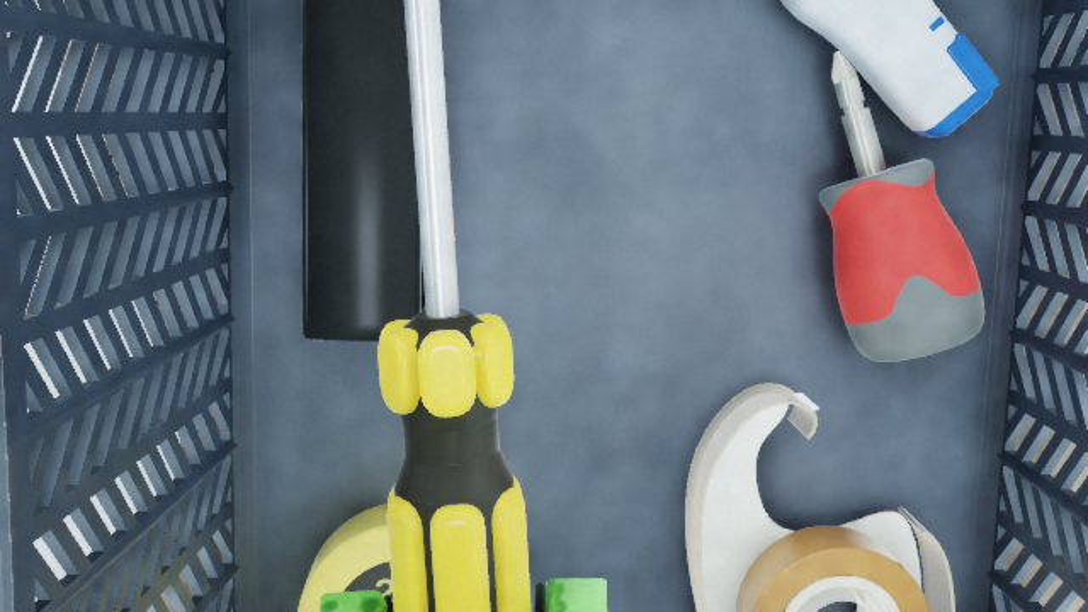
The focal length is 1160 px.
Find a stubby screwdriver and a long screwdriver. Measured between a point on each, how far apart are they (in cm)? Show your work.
Stubby screwdriver: pixel (918, 284), depth ≈ 27.2 cm
Long screwdriver: pixel (454, 364), depth ≈ 12.7 cm
Offset across the image ≈ 9.9 cm
Depth offset = 27.2 - 12.7 = 14.5 cm
Straight-line distance = √(offset across the image² + depth offset²) = √(9.9² + 14.5²) = 17.6 cm
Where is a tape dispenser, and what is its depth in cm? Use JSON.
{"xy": [731, 549], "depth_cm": 31.2}
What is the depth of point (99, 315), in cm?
22.0
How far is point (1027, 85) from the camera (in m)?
0.301
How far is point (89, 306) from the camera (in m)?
0.215
